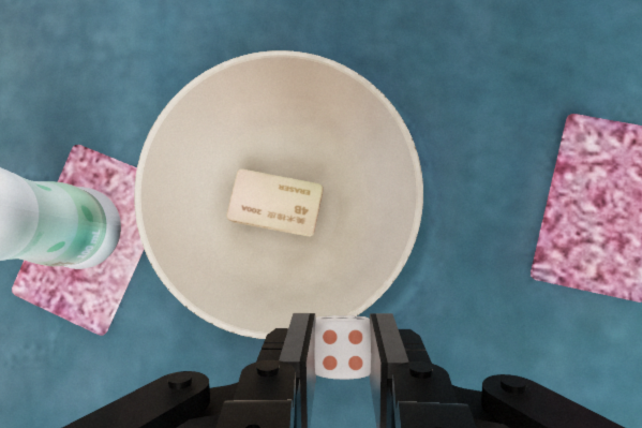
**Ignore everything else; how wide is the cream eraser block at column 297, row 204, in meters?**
about 0.026 m

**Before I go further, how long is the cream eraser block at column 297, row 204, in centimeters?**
about 4.2 cm

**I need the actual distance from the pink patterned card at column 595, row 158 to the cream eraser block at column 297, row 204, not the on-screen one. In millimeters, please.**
about 149 mm

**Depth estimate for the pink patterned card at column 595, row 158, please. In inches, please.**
about 9.7 in

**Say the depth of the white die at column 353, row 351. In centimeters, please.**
about 14.8 cm

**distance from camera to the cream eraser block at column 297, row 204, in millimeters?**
about 236 mm

